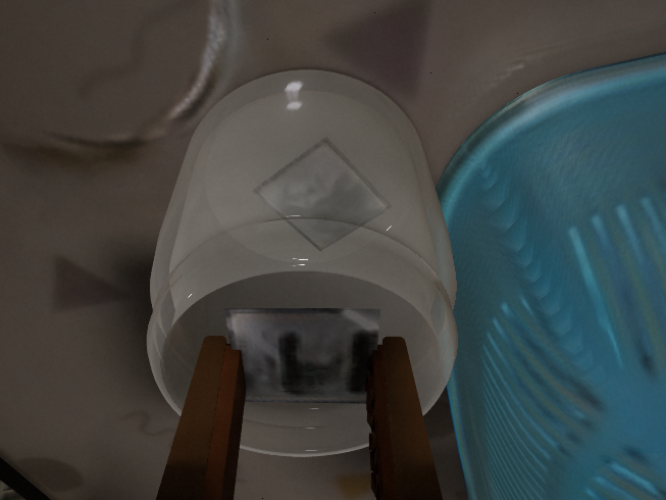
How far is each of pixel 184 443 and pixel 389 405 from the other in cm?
3.5

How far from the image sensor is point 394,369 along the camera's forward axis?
0.110m

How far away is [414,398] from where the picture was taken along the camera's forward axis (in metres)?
0.105

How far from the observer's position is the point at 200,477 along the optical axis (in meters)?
0.094

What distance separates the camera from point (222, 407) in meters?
0.104

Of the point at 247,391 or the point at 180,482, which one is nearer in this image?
the point at 180,482

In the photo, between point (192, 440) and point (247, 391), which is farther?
point (247, 391)

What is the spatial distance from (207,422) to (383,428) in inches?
1.17

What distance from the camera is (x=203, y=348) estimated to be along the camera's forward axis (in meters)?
0.113

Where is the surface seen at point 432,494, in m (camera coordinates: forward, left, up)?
(0.092, -0.015, -0.037)

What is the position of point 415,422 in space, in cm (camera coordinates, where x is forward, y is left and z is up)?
(10.1, -1.4, -2.9)

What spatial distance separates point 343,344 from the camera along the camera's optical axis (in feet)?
0.363

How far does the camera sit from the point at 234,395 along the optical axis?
10.6cm

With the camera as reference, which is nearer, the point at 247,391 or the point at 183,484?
the point at 183,484

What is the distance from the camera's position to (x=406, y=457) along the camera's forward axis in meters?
0.097

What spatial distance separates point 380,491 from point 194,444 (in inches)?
1.22

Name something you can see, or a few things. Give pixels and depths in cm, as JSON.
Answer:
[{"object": "small rectangular packet", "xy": [336, 357], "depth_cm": 11.2}]
